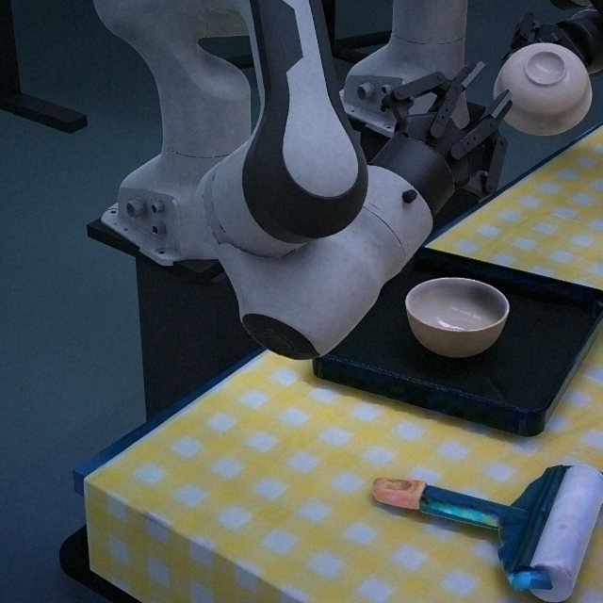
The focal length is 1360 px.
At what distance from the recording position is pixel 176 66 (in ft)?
5.235

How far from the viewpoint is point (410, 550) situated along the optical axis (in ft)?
4.191

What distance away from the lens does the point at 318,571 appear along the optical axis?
49.32 inches

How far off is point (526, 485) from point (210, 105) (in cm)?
59.9

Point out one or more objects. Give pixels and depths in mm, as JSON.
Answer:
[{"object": "lint roller", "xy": [583, 502], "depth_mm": 1271}, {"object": "bowl", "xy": [552, 73], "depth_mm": 1588}]

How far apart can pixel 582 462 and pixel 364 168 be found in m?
0.490

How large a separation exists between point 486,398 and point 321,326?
1.407ft

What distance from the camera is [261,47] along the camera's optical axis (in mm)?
1065

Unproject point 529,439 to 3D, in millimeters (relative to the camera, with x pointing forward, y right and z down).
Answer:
(1426, 239, 145)

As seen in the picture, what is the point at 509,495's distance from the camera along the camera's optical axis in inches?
53.06

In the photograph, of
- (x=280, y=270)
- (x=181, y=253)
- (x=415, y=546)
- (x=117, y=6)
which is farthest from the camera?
(x=181, y=253)

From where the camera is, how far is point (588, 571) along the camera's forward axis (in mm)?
1254

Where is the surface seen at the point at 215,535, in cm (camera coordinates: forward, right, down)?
(129.4, -8.2, 22.4)

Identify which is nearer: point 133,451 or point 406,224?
point 406,224

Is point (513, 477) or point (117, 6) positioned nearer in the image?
point (513, 477)

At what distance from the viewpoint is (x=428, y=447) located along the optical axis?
141.4 centimetres

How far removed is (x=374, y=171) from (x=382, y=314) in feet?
1.567

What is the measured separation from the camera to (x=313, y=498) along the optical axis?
1341 mm
